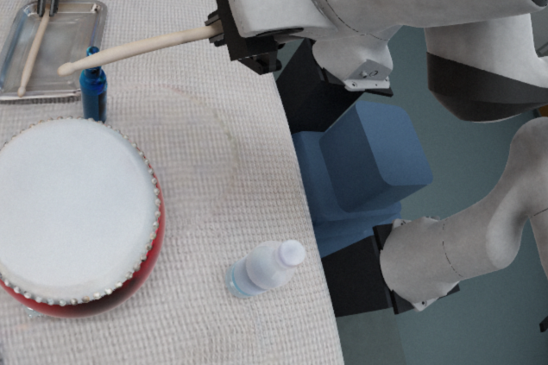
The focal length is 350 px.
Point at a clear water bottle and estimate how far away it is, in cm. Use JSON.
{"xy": [262, 276], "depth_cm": 38.9}
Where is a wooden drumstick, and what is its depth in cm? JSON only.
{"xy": [173, 37], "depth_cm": 33.2}
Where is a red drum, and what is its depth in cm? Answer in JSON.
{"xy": [36, 217], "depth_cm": 29.8}
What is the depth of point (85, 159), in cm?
34.0
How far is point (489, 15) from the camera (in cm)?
14.3
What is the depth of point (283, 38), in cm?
27.3
